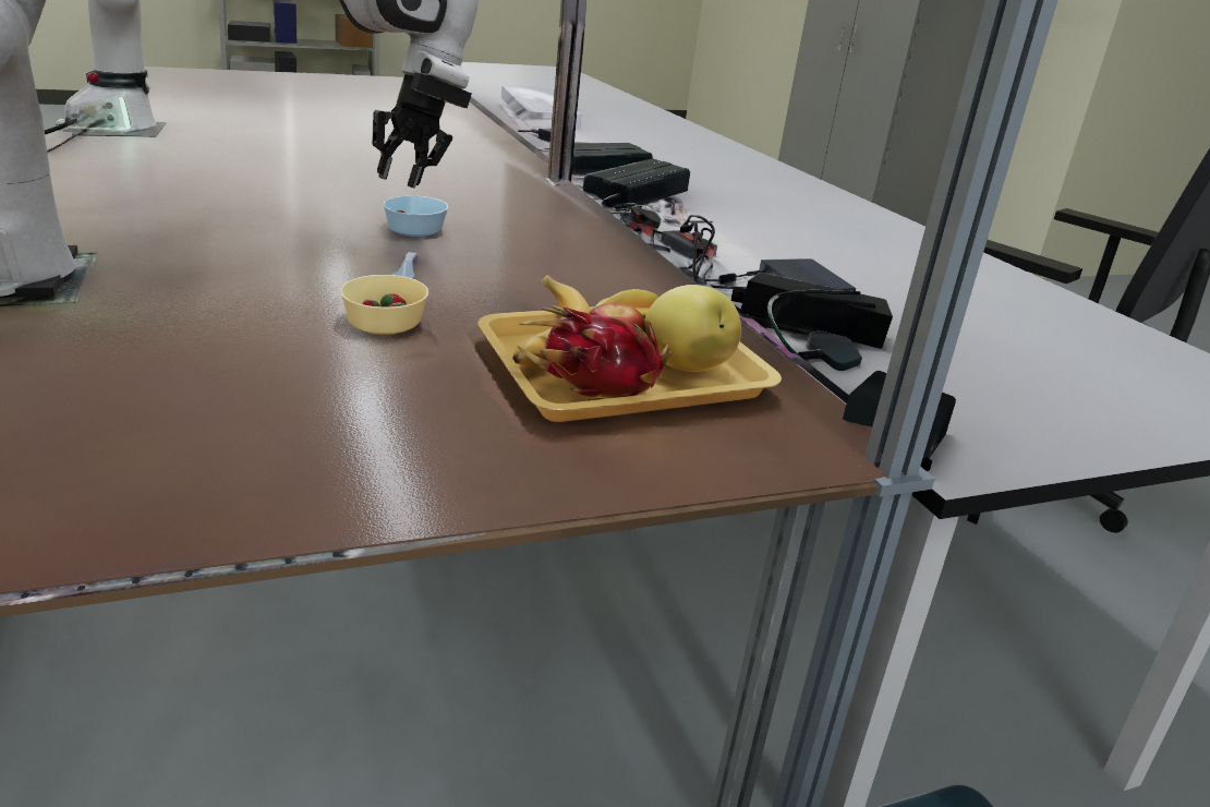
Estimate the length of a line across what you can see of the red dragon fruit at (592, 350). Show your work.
Actual size ≈ 9.5 cm
Edges: (585, 396), (599, 316)
Size in pixels = √((599 - 585)² + (396 - 316)²) = 81 px
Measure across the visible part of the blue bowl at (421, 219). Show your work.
Actual size ≈ 10.7 cm
Edges: (385, 216), (445, 216)
Size in pixels = 445 - 385 = 60 px
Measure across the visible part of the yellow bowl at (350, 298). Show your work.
Actual size ≈ 10.6 cm
Edges: (344, 304), (424, 304)
Size in pixels = 424 - 344 = 80 px
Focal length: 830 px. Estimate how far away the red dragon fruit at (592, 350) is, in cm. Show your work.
Distance = focal length × actual size / size in pixels = 830 × 9.5 / 81 = 97.3 cm
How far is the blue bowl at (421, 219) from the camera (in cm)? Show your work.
Distance = focal length × actual size / size in pixels = 830 × 10.7 / 60 = 148.0 cm
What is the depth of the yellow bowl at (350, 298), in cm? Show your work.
Distance = focal length × actual size / size in pixels = 830 × 10.6 / 80 = 110.0 cm
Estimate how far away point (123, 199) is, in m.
1.557
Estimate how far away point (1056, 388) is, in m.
1.174
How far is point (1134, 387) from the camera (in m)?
1.200
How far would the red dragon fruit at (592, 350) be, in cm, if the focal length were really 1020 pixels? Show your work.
Distance = focal length × actual size / size in pixels = 1020 × 9.5 / 81 = 119.6 cm
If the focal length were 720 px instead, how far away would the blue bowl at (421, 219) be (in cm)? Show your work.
Distance = focal length × actual size / size in pixels = 720 × 10.7 / 60 = 128.4 cm
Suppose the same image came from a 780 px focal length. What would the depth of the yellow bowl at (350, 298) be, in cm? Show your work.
Distance = focal length × actual size / size in pixels = 780 × 10.6 / 80 = 103.3 cm
